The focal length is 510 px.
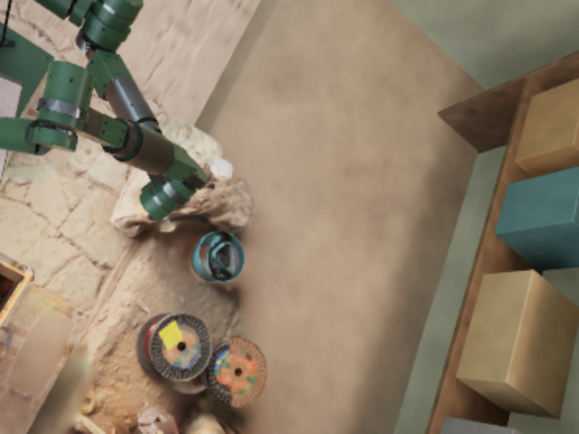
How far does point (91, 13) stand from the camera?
0.961 meters

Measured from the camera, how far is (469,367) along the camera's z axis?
205.1 cm

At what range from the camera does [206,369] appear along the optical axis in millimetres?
1910

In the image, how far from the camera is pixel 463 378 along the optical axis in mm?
2047

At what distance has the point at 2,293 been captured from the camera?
3.527 ft

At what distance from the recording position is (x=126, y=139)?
2.175ft

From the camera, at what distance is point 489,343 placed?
2058mm

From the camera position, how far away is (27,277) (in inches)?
39.15

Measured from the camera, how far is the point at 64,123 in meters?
0.550
